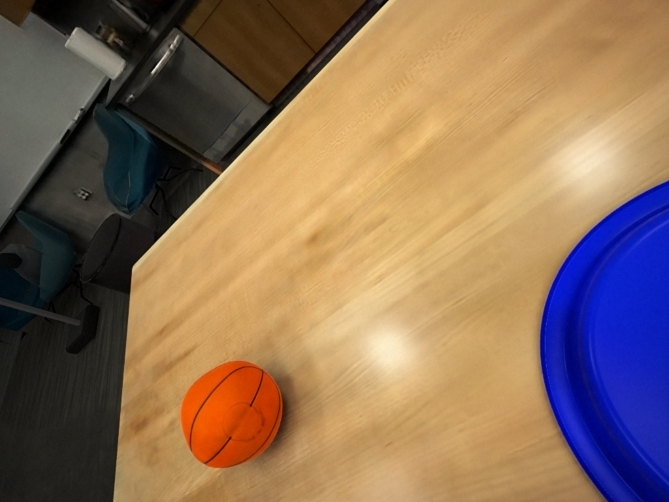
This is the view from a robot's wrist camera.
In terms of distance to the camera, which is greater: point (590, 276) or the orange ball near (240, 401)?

orange ball near (240, 401)

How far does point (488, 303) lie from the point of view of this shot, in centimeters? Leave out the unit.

27.4

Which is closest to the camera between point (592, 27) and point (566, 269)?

point (566, 269)

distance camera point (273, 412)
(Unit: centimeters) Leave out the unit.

32.1

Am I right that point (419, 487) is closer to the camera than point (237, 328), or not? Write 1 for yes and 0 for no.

1

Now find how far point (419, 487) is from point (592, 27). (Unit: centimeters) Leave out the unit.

37.2

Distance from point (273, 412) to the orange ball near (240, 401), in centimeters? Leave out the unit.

3.2

